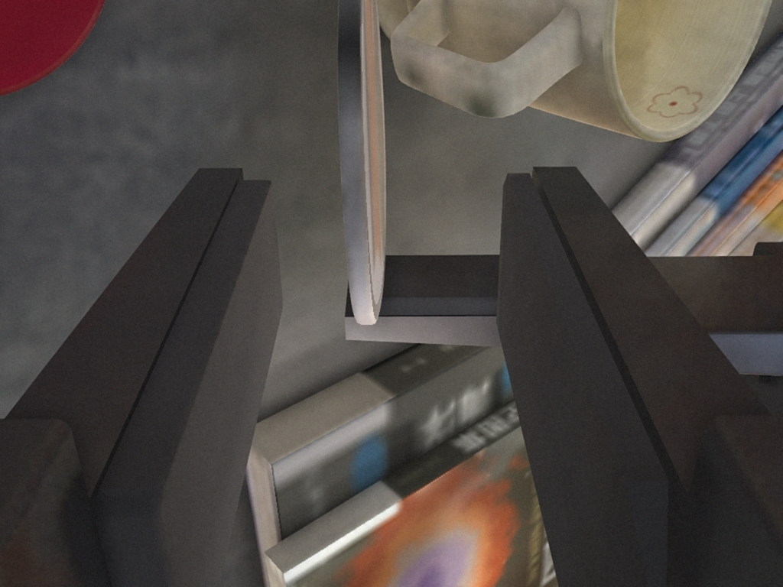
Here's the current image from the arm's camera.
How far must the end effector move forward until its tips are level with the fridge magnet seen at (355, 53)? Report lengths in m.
0.013 m.

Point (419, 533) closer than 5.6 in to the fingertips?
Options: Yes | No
No

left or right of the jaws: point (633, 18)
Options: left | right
right

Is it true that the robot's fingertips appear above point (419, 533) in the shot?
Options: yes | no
yes

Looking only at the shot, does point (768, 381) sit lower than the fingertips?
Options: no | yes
yes

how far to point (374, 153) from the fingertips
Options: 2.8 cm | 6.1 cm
2.8 cm

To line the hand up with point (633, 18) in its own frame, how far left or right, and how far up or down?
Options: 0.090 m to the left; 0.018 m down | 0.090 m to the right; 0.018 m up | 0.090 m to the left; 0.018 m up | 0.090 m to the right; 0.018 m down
0.090 m to the right; 0.018 m down

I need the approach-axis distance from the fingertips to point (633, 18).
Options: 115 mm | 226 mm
226 mm

